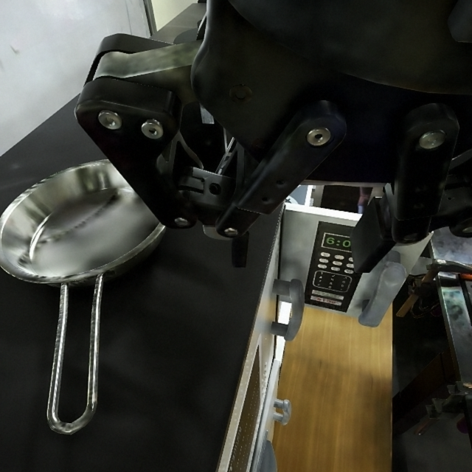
**Question:** Need to align with the spot at pixel <49, 199>: what's my horizontal and vertical correction in cm? No need to be exact.
**Answer:** 18 cm left, 8 cm up

**Question:** The silver frying pan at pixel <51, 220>, left of the hand or right of it?
**Answer:** Left

**Question:** Which way and how far, horizontally and vertically, to line the fingers up with the spot at pixel <51, 279> in cm? No need to be exact.
**Answer:** 14 cm left, 0 cm down

